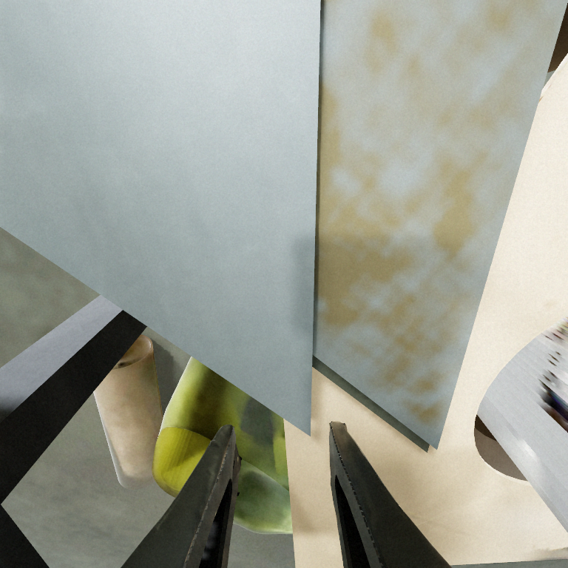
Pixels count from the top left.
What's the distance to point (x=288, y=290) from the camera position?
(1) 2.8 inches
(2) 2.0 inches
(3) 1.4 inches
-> 1
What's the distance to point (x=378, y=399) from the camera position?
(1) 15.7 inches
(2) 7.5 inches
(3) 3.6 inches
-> 3
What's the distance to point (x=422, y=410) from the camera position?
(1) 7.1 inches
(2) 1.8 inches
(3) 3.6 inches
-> 3
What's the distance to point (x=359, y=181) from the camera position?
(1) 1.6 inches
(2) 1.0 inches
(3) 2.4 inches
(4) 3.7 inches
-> 3
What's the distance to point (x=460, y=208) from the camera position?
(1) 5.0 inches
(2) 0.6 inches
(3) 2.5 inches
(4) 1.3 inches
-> 3
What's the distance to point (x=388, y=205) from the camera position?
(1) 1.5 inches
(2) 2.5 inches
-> 2
